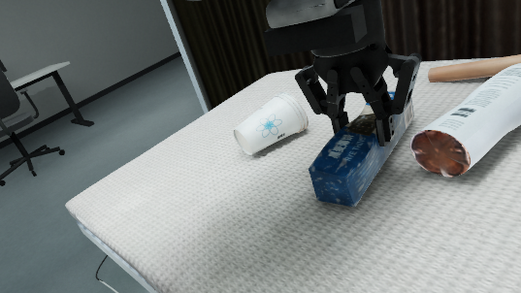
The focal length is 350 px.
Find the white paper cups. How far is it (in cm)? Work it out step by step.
Position in the image: (246, 135)
Edges: (239, 146), (301, 104)
Apparent size = √((301 − 239)² + (146 − 104)²) = 75 px
True size ≈ 11.8 cm
Depth = focal length × true size ÷ apparent size = 350 × 11.8 ÷ 75 = 55.1 cm
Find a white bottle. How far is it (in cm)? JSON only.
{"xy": [497, 107], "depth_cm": 36.5}
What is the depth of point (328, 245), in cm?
34.5
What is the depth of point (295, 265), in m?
0.339
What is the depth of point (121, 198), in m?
0.588
